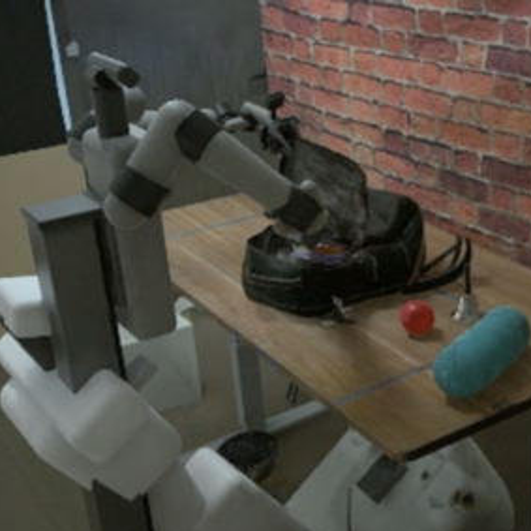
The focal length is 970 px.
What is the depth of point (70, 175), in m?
3.832
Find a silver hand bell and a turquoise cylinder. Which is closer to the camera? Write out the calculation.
Silver hand bell: at (470, 304), depth ~ 216.9 cm
Turquoise cylinder: at (492, 333), depth ~ 190.6 cm
Compare the depths: 190.6 < 216.9
Closer: turquoise cylinder
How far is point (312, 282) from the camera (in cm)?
216.6
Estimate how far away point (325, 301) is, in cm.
217.6
